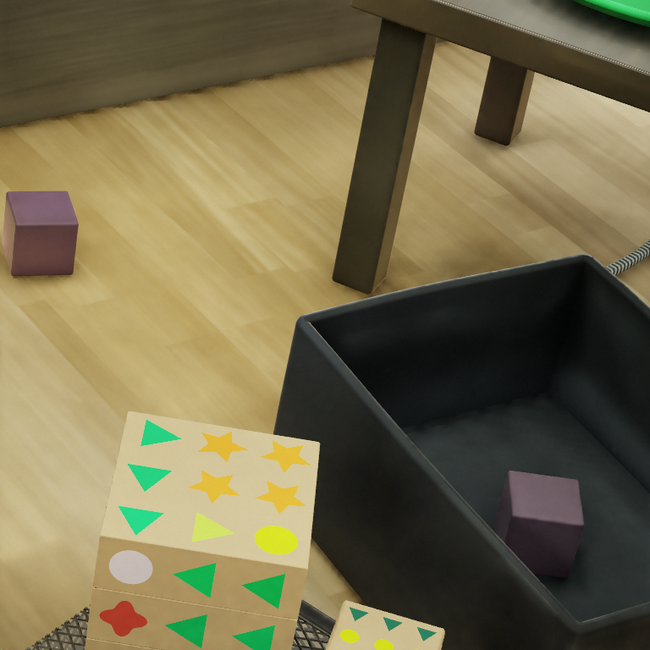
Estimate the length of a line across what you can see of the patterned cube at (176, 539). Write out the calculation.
Physical size ≈ 5.5 cm
Endpoints: (100, 529), (308, 557)
Size in the image = √((308 − 100)² + (557 − 529)²) = 210 px
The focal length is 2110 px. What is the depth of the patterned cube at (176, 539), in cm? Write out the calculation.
Distance = focal length × physical size ÷ size in the image = 2110 × 5.5 ÷ 210 = 55.3 cm
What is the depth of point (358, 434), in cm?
70.3
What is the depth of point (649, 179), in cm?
100.2
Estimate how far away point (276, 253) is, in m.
0.90
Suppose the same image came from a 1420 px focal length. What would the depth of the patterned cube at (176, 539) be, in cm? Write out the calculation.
Distance = focal length × physical size ÷ size in the image = 1420 × 5.5 ÷ 210 = 37.2 cm
